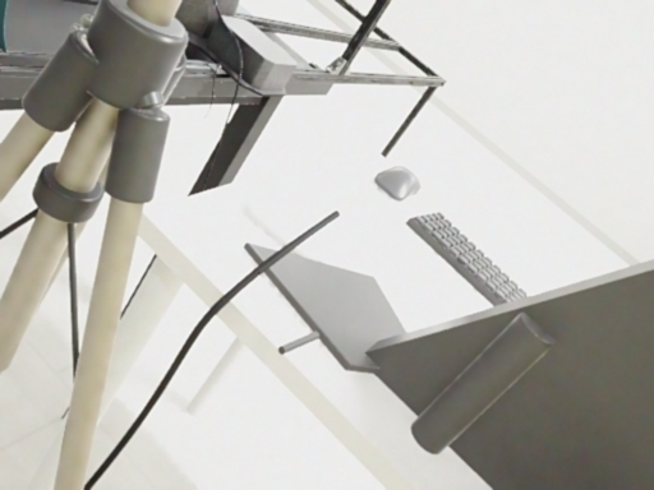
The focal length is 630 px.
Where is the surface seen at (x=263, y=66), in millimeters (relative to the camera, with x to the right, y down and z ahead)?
(-87, -244, 861)

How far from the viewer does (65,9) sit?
797mm

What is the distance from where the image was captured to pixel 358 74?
1.299 m

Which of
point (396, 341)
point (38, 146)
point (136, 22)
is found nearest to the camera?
point (136, 22)

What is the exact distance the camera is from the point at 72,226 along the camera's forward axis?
52.2 centimetres

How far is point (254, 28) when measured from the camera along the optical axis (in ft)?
3.065

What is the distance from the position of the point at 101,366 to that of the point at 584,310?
398mm

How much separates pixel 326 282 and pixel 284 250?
125mm

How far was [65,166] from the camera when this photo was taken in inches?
19.37

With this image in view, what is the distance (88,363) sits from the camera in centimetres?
52.1

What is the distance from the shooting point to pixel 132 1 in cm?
42.8

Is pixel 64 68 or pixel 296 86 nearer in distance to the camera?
pixel 64 68

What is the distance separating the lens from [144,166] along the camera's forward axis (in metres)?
0.465

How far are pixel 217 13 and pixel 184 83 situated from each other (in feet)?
0.379

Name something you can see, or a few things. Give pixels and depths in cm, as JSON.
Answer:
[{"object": "keyboard", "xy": [463, 260], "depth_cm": 89.4}, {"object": "mouse", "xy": [399, 189], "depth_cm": 97.2}]

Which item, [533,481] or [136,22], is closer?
[136,22]

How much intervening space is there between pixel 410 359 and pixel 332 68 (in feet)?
2.442

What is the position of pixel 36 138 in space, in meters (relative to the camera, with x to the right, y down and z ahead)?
(-0.216, -0.079, 0.467)
